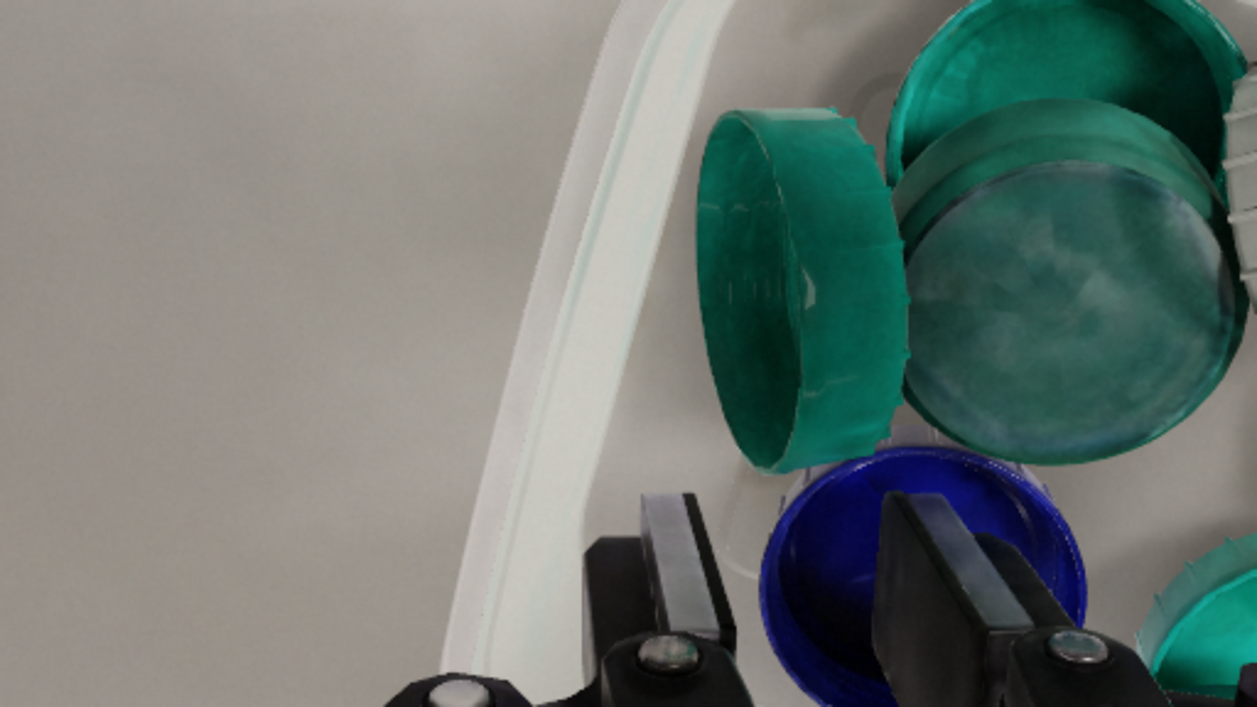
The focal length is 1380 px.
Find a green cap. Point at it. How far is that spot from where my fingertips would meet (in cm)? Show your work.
Where the fingertips would meet: pixel (783, 575), depth ≈ 16.8 cm
Green cap: pixel (781, 276), depth ≈ 17.3 cm
Ahead = object depth - fingertip depth = 17.3 - 16.8 = 0.5 cm
Right of the fingertips ≈ 0.0 cm
Down from the fingertips ≈ -3.7 cm
Distance = √(ahead² + right² + down²) = √(0.5² + 0.0² + (-3.7)²) = 3.7 cm
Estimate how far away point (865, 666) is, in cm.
18.5
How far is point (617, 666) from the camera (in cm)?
12.0
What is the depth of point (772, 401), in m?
0.167
